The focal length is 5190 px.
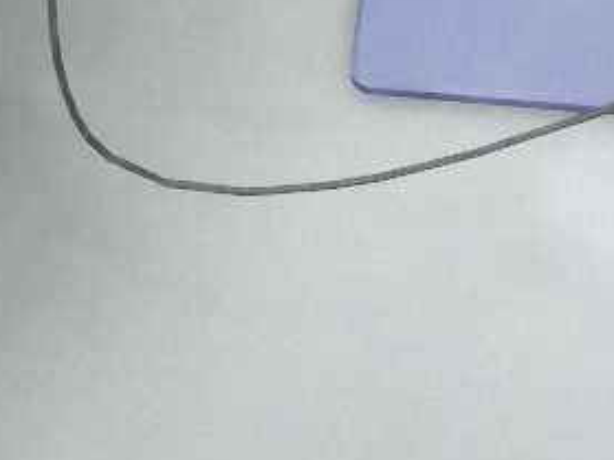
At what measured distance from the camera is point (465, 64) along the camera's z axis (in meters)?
2.58

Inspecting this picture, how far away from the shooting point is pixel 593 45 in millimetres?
2585

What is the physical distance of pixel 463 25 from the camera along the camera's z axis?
259.2cm

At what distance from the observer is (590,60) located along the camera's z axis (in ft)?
8.46

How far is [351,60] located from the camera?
258.1 cm
